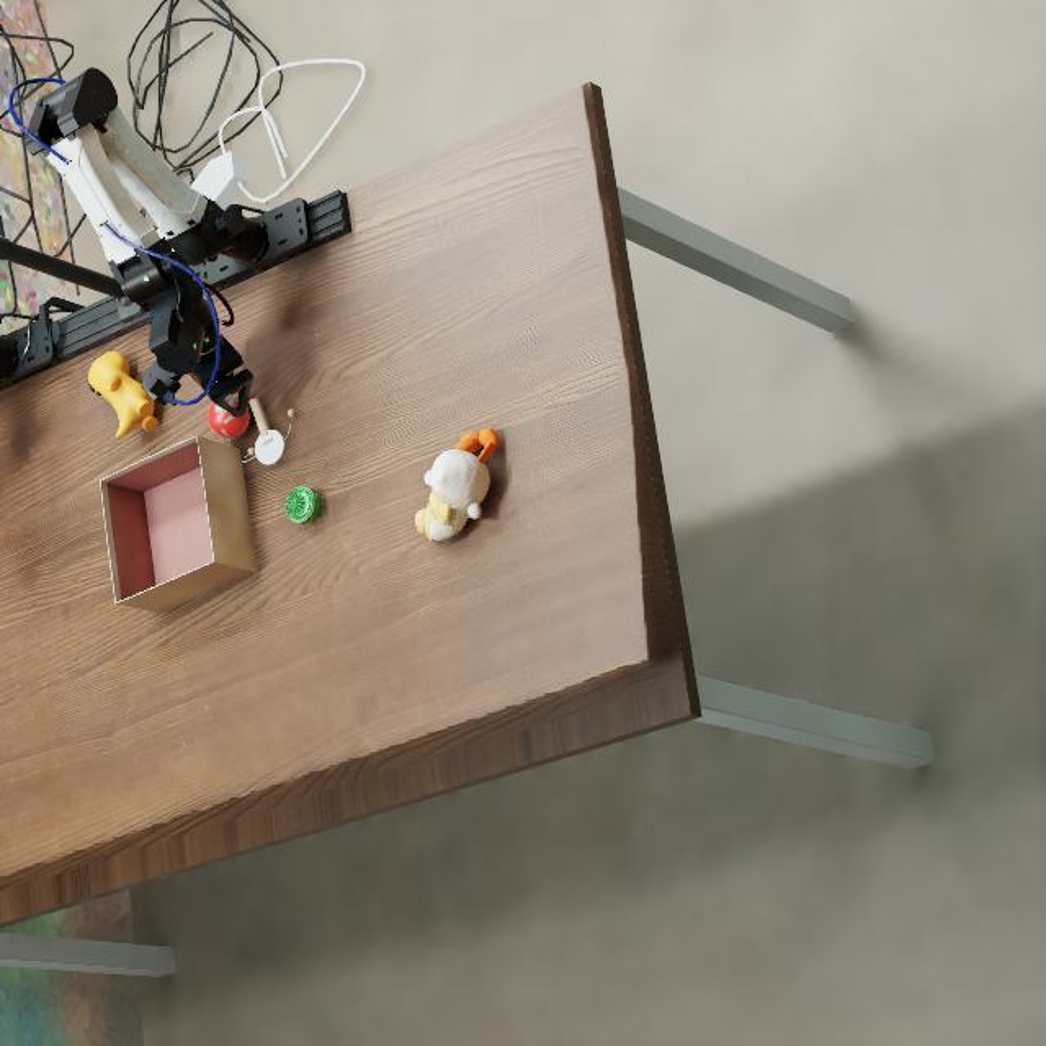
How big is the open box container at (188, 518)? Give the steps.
Physical span ≈ 21.7 cm
Edges: (166, 449), (188, 601)
Span in pixels = sqrt((188 - 166)^2 + (601 - 449)^2) = 154 px
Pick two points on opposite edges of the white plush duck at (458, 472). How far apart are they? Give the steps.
Physical span ≈ 14.8 cm
Edges: (442, 540), (469, 433)
Span in pixels = sqrt((469 - 442)^2 + (540 - 433)^2) = 110 px
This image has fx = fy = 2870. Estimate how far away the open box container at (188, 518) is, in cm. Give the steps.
Distance from the camera = focal length * physical span / span in pixels = 2870 * 21.7 / 154 = 404.4 cm
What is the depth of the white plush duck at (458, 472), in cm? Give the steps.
Distance from the camera = focal length * physical span / span in pixels = 2870 * 14.8 / 110 = 386.1 cm
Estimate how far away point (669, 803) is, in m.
4.447
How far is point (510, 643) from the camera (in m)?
3.729
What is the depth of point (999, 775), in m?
4.126
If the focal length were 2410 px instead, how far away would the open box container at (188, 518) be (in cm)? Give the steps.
Distance from the camera = focal length * physical span / span in pixels = 2410 * 21.7 / 154 = 339.6 cm
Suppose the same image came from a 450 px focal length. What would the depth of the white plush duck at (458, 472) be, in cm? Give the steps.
Distance from the camera = focal length * physical span / span in pixels = 450 * 14.8 / 110 = 60.5 cm
